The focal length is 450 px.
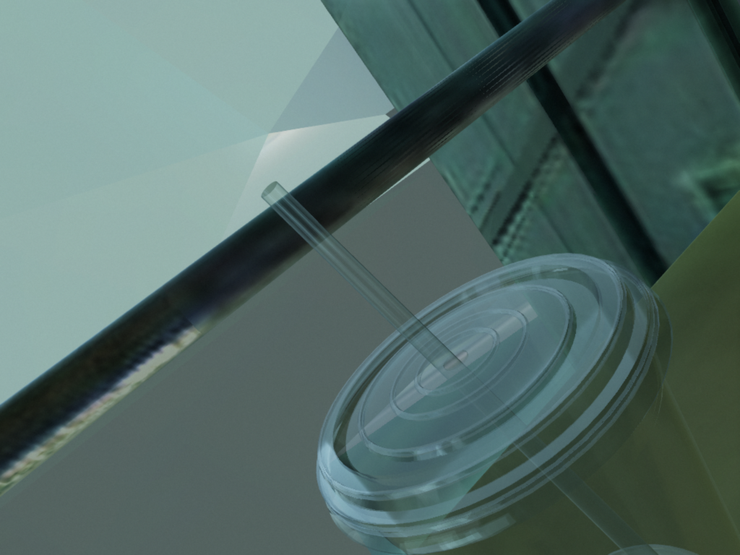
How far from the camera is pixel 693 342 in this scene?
9.22 inches

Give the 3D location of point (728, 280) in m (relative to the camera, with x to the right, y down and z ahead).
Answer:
(0.204, 0.002, 0.257)

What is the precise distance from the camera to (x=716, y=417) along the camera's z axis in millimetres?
192

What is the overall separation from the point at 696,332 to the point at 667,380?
3.6 cm

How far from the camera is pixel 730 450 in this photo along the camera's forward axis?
0.579ft

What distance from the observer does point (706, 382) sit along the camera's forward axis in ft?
0.686

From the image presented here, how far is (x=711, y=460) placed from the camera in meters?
0.178

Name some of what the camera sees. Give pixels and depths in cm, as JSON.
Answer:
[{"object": "clear plastic container", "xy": [399, 491], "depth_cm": 8.3}, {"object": "drinking straw", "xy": [292, 212], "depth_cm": 11.9}]

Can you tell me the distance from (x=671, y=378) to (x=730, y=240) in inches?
4.92

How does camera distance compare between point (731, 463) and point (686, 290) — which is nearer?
point (731, 463)

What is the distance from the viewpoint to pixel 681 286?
27.8 centimetres

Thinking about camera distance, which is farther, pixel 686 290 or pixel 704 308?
pixel 686 290

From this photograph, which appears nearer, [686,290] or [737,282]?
[737,282]

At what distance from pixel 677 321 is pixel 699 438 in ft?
0.284

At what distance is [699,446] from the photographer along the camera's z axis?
0.609 feet

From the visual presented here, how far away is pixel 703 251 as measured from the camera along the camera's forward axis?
0.294 metres

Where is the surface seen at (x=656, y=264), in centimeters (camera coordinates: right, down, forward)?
(38.3, -1.8, 60.2)

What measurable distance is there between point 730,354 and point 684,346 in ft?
0.075
